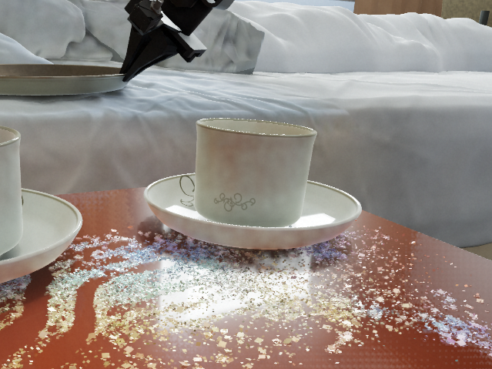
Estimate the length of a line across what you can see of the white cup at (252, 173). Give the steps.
True size ≈ 6.6 cm
Opposite edges: (195, 169), (307, 177)
Size in pixels = √((307 − 195)² + (177 − 169)²) = 112 px
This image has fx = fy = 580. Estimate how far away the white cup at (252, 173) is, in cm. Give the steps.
Distance from the camera = focal length × true size / size in pixels = 580 × 6.6 / 112 = 34.2 cm
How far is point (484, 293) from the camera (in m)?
0.301
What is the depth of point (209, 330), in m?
0.249
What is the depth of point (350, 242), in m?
0.366
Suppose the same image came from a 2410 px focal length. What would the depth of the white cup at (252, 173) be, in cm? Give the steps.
Distance from the camera = focal length × true size / size in pixels = 2410 × 6.6 / 112 = 142.0 cm
